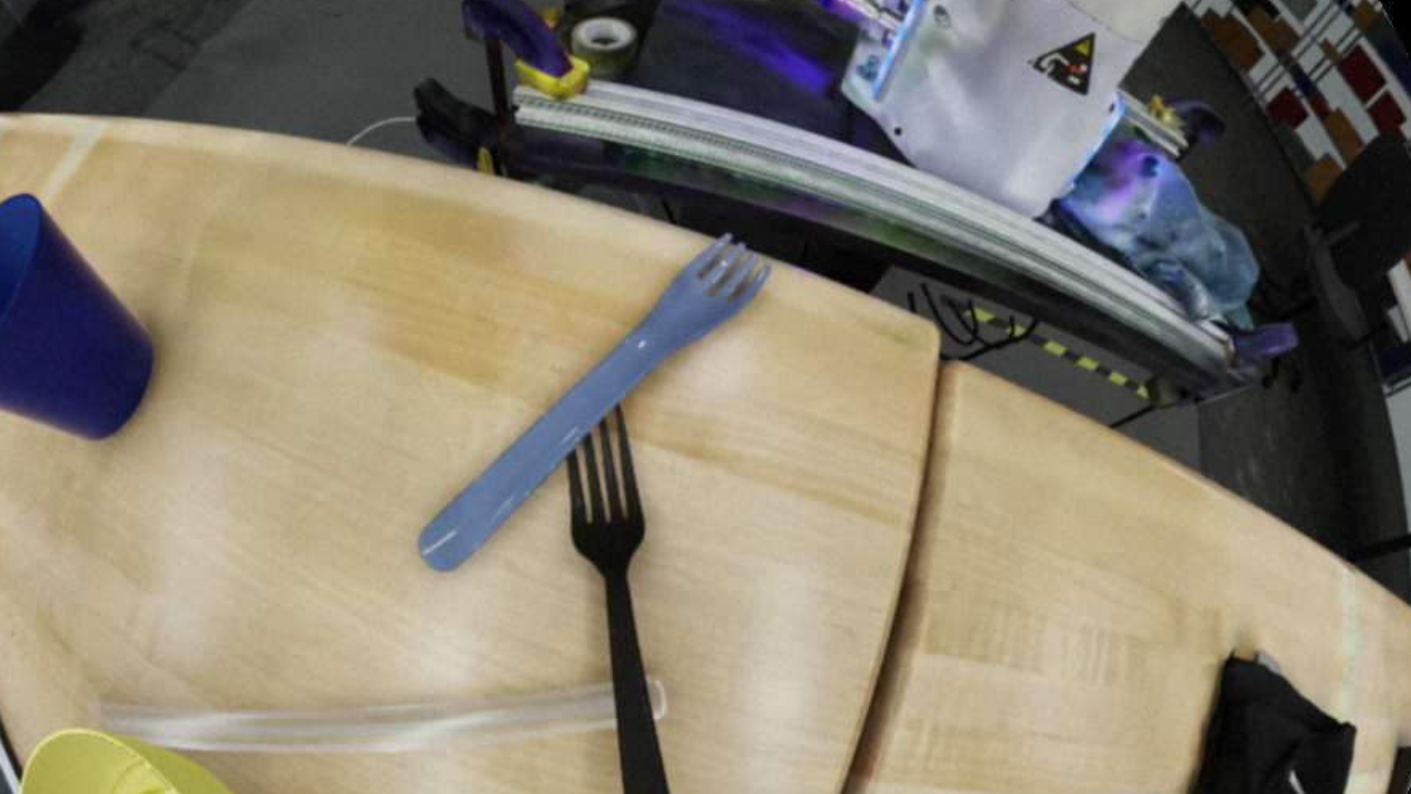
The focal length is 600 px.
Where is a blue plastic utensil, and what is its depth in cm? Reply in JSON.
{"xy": [440, 549], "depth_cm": 19.5}
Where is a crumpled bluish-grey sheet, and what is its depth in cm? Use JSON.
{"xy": [1151, 221], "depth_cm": 27.7}
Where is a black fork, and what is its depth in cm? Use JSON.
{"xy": [645, 786], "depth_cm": 14.4}
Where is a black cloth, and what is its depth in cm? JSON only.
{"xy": [1237, 705], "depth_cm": 16.9}
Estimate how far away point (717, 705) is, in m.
0.188
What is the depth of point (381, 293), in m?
0.230
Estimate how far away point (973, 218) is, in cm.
28.6
